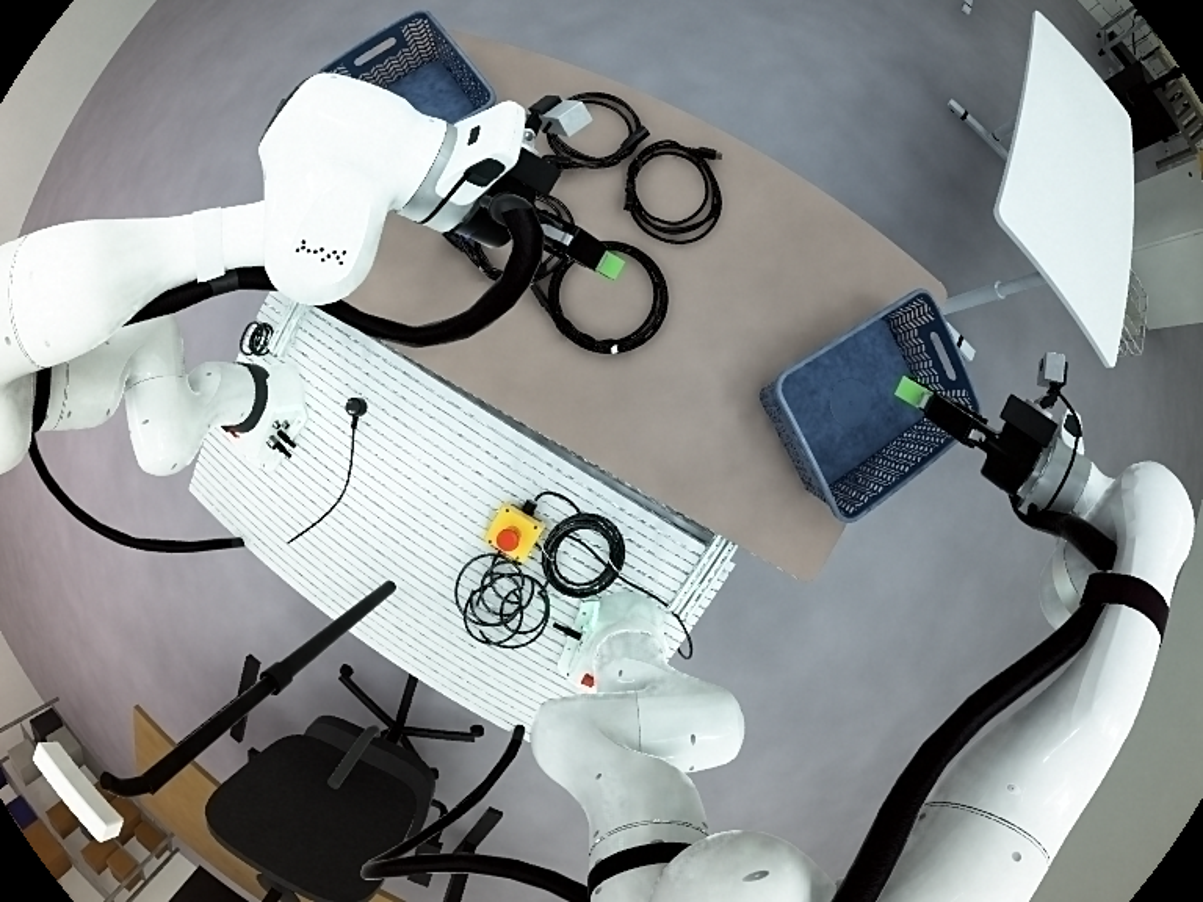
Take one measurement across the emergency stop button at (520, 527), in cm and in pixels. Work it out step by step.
Physical size ≈ 8.0 cm
Endpoints: (496, 514), (538, 538)
Apparent size = √((538 − 496)² + (538 − 514)²) = 48 px
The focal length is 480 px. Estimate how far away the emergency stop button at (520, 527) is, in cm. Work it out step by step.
Depth = focal length × physical size / apparent size = 480 × 8.0 / 48 = 80.0 cm
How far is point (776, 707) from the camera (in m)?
1.663
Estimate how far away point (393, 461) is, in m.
0.825
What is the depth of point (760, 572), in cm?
162.7
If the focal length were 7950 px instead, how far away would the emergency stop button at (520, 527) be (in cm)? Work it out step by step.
Depth = focal length × physical size / apparent size = 7950 × 8.0 / 48 = 1325.0 cm
